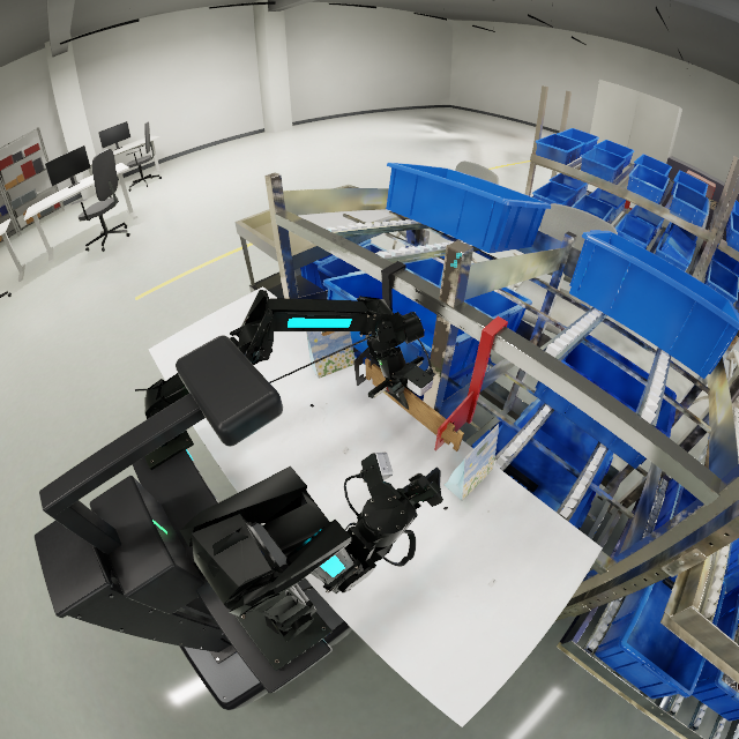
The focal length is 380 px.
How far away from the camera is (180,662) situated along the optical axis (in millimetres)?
1050

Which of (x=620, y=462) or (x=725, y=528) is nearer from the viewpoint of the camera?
(x=725, y=528)

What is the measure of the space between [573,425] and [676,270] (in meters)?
0.869

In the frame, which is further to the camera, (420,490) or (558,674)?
(558,674)

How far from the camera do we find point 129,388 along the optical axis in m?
2.054

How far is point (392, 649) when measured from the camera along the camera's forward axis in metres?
0.585

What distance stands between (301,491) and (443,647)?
0.543 meters

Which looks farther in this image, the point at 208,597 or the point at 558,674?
the point at 558,674

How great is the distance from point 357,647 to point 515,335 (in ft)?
4.100

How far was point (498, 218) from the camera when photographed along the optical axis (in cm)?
96.4

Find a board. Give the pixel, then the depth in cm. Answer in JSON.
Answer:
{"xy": [424, 410], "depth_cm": 84.3}

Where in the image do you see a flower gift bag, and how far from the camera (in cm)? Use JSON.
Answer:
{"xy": [484, 465], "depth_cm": 80.6}

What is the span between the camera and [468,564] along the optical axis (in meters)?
0.703

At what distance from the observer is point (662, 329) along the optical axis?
2.401ft

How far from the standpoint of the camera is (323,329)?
2.349 ft

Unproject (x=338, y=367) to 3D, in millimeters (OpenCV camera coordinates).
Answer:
(-88, -5, 1086)

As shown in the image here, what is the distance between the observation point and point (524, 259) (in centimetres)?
92.8

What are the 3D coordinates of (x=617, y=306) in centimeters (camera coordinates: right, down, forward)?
(62.8, -16.0, 80.8)

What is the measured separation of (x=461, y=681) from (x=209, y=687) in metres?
0.855
